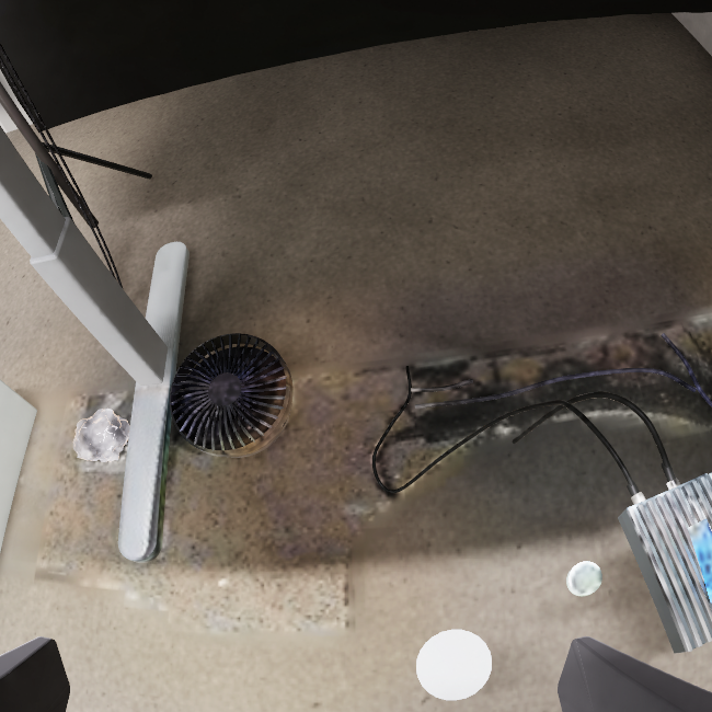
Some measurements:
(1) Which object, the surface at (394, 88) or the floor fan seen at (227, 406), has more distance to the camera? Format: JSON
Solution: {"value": "surface at (394, 88)"}
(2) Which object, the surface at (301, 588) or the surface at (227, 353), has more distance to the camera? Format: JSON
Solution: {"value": "surface at (227, 353)"}
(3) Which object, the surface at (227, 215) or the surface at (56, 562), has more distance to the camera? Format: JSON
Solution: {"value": "surface at (227, 215)"}
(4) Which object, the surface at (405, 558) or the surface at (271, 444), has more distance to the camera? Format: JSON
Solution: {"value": "surface at (271, 444)"}
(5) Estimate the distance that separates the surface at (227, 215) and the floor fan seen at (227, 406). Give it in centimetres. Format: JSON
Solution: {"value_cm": 53.3}
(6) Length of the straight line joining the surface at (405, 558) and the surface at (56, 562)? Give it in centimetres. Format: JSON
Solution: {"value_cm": 59.2}
